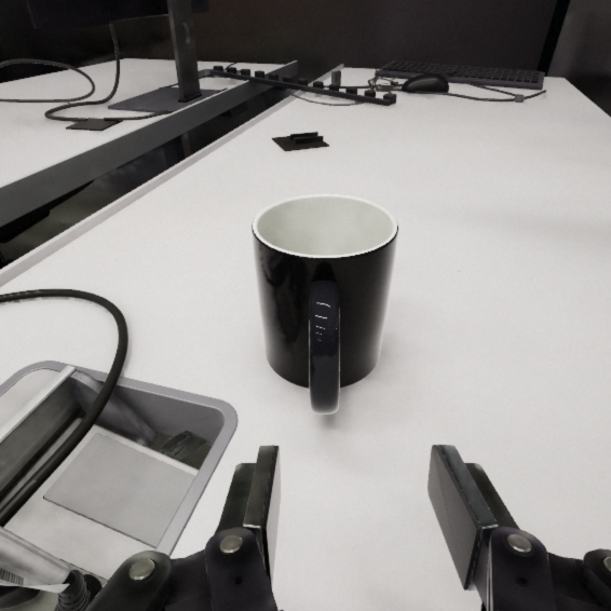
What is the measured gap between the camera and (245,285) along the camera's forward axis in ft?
1.17

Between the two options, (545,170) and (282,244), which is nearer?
(282,244)

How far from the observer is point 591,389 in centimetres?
25.6

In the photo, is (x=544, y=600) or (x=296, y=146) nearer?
(x=544, y=600)

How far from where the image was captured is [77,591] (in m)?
0.17

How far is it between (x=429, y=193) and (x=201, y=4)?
0.87 metres

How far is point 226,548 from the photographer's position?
0.09 meters

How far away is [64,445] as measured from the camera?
220 millimetres

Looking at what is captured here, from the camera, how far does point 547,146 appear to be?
67.9 cm

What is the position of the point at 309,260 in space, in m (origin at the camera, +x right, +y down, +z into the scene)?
(0.002, -0.022, 0.202)

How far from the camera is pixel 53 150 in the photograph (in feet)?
2.17

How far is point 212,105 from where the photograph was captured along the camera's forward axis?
929 millimetres

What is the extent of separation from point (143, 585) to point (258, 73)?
1.21 meters

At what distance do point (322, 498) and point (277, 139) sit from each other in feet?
2.06

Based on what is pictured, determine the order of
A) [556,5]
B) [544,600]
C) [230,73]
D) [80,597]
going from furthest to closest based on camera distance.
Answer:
1. [556,5]
2. [230,73]
3. [80,597]
4. [544,600]

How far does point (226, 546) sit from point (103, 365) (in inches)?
8.78

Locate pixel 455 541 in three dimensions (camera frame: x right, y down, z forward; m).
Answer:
(0.042, 0.066, 0.111)
